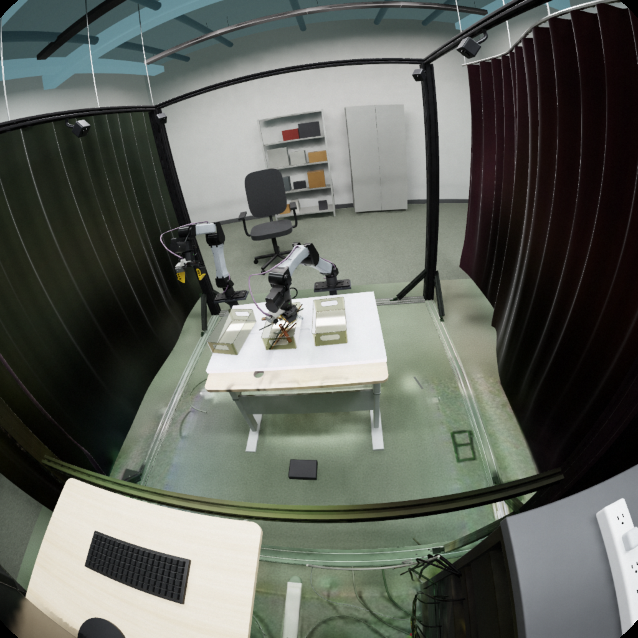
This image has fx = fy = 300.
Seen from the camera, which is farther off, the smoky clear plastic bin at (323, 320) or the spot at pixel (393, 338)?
the spot at pixel (393, 338)

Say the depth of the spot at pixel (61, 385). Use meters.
about 1.25 meters

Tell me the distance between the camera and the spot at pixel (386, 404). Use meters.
about 1.77 meters

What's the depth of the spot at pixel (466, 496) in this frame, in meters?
about 0.61 meters

